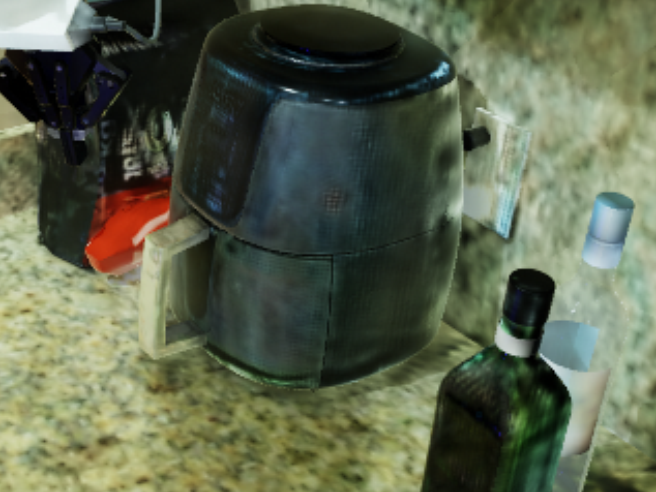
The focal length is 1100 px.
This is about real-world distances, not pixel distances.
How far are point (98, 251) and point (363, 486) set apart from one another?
0.410 m

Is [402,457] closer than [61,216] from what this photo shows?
Yes

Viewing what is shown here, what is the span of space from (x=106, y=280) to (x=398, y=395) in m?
0.365

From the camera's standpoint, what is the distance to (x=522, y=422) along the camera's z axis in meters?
0.767

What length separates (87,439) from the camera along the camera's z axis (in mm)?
1023

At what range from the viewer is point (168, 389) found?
3.598 feet

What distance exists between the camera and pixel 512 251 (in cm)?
114.9

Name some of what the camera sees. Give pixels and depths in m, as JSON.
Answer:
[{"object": "black air fryer", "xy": [350, 139], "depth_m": 0.975}]

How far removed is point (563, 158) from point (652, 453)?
301mm

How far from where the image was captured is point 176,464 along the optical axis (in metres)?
1.007

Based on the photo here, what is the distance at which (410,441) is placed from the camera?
1.069 meters

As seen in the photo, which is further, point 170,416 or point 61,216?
point 61,216

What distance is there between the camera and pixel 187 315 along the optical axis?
1.135 m

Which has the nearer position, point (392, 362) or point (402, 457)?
point (402, 457)

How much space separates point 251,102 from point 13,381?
0.371m

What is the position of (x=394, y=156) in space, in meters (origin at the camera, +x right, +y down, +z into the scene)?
(0.060, -0.082, 1.005)

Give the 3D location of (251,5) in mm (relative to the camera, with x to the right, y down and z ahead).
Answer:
(-94, -297, 1350)

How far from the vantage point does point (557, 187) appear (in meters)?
1.080
